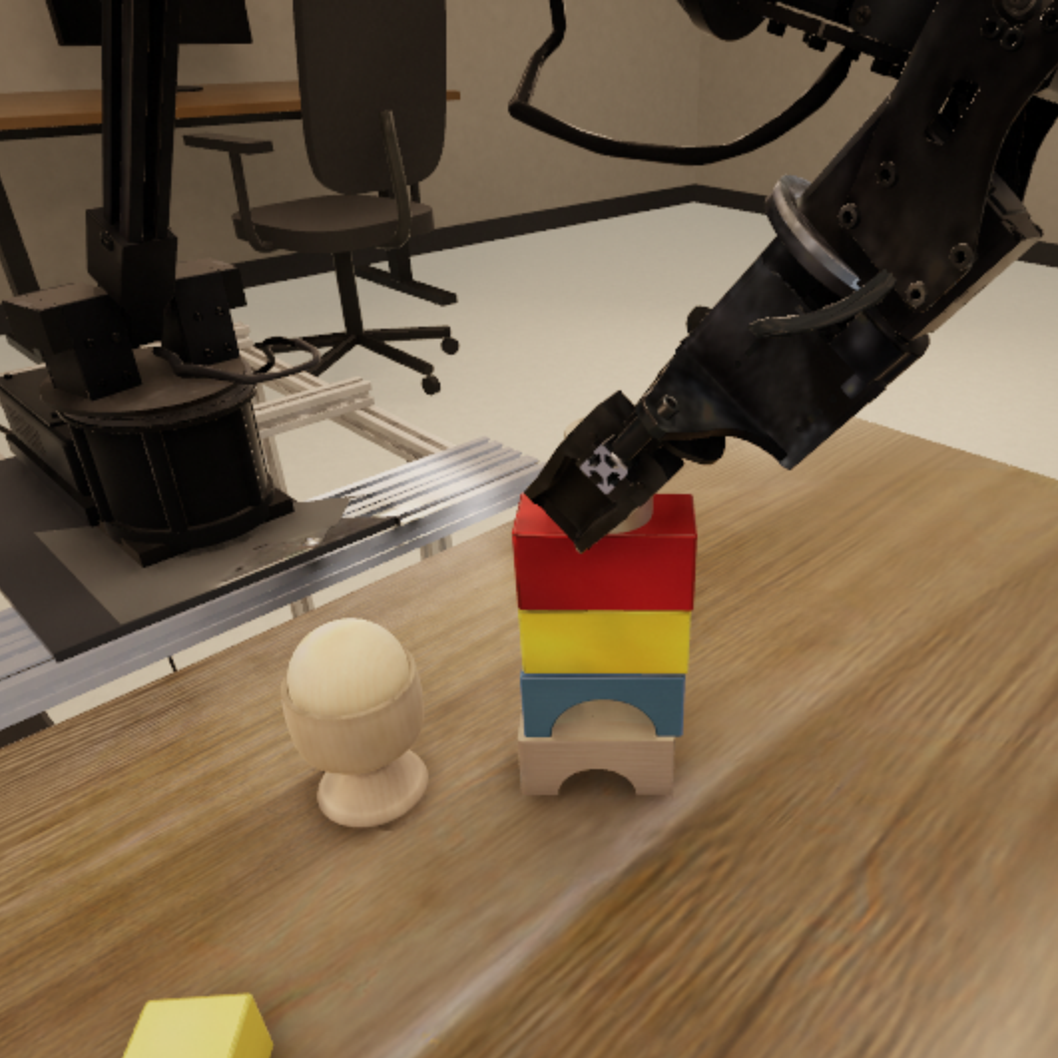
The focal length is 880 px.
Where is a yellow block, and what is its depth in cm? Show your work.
Pixel: (600, 650)
Opposite edges: (520, 641), (689, 641)
Size in pixels = 689 - 520 = 169 px
Real size ~ 6.0 cm
Depth = focal length * real size / size in pixels = 880 * 6.0 / 169 = 31.2 cm
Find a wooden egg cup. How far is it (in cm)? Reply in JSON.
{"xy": [357, 778], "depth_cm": 33.7}
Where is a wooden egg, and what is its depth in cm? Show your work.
Pixel: (369, 668)
Opposite edges: (288, 666), (407, 666)
Size in pixels = 407 - 288 = 119 px
Real size ~ 4.0 cm
Depth = focal length * real size / size in pixels = 880 * 4.0 / 119 = 29.6 cm
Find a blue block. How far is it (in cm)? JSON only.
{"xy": [566, 690], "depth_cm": 32.4}
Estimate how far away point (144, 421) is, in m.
0.433
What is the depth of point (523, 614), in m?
0.307
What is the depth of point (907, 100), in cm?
18.8
